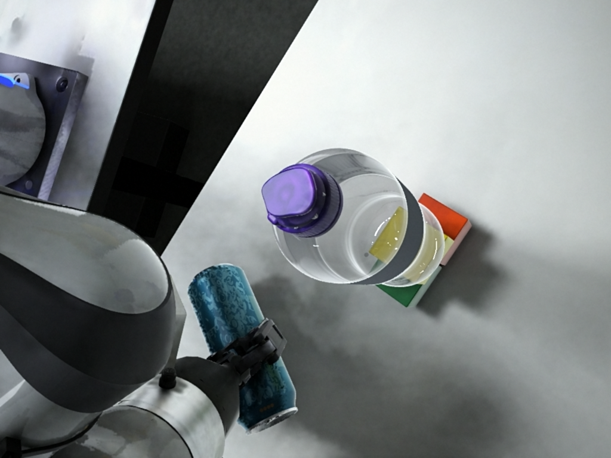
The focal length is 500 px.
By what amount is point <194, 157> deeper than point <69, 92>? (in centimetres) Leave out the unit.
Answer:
84.2
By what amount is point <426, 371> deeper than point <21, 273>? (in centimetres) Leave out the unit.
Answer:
31.1
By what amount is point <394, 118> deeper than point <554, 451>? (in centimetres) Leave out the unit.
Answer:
9.5
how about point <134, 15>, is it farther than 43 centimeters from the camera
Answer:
yes
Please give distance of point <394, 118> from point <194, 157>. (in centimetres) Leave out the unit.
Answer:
109.5
